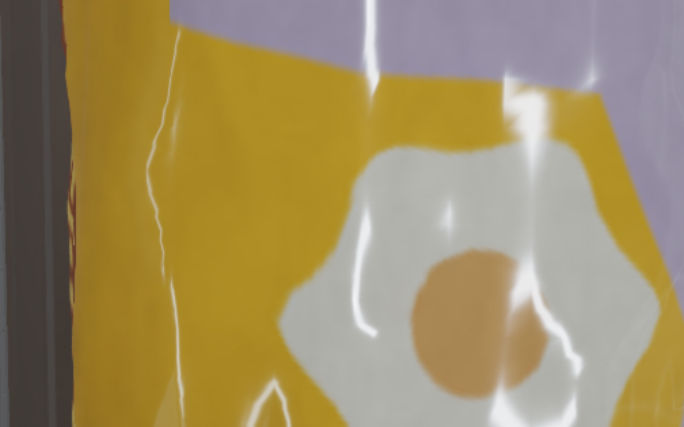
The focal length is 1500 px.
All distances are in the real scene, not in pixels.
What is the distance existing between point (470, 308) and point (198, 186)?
22 mm

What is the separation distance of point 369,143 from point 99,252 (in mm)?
26

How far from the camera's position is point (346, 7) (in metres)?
0.105

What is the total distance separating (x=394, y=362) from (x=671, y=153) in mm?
26

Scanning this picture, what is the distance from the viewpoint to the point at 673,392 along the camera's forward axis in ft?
0.376

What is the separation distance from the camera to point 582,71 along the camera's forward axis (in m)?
0.109

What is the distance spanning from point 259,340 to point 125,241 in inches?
0.54

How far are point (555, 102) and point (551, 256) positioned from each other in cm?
1.1

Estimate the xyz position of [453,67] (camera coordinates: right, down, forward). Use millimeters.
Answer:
(8, -10, 107)

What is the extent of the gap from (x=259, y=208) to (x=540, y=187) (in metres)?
0.020

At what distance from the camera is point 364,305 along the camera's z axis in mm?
108

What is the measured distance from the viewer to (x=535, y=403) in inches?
4.38

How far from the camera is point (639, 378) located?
0.113m

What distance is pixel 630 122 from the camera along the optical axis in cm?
11.0

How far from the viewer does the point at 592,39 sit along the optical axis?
108 mm

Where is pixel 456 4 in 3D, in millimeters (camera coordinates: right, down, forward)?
(8, -15, 106)

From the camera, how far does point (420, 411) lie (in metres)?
0.110

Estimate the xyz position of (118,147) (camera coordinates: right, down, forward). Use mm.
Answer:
(-17, -5, 114)
